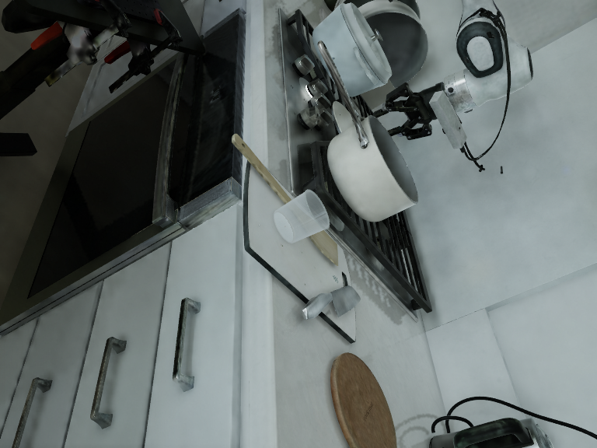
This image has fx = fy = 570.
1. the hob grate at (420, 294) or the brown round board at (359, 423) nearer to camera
Looks like the brown round board.
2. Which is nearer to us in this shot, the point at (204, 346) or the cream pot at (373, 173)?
The point at (204, 346), I think.
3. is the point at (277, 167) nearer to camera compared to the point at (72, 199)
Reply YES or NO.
YES
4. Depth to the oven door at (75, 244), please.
The oven door at (75, 244) sits about 1.28 metres away.
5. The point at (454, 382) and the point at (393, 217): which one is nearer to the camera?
The point at (454, 382) is nearer the lens.
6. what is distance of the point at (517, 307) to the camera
The point at (517, 307) sits about 1.29 metres away.
